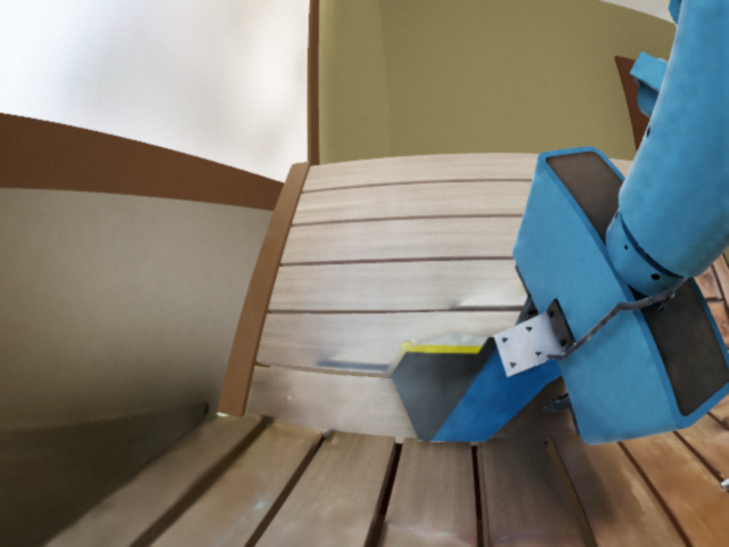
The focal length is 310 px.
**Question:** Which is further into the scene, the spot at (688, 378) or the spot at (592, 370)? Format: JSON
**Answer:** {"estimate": "spot at (592, 370)"}

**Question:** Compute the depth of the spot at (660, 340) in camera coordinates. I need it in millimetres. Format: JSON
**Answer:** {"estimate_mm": 77}

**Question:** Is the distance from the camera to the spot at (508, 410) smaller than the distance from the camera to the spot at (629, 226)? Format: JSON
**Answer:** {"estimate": false}

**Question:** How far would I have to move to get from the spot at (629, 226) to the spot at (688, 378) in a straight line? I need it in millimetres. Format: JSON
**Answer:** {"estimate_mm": 63}

